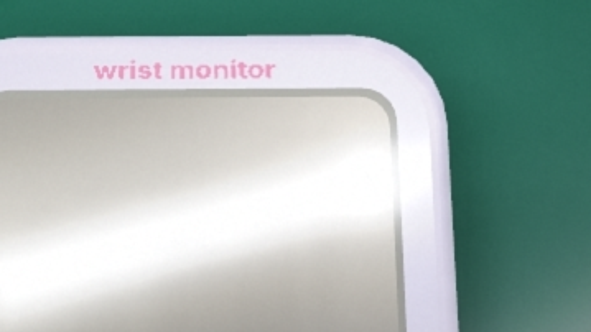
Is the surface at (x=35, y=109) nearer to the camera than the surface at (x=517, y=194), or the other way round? The surface at (x=35, y=109)
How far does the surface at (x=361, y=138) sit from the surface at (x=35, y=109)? 43 mm
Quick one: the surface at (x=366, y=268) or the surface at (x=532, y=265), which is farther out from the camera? The surface at (x=532, y=265)
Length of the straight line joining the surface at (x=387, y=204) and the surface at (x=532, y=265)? 40 mm
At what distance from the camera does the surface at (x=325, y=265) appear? 140 mm
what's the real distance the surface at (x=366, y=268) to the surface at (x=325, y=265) 5 mm
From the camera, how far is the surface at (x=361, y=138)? 144 mm
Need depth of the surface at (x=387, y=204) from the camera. 142 mm
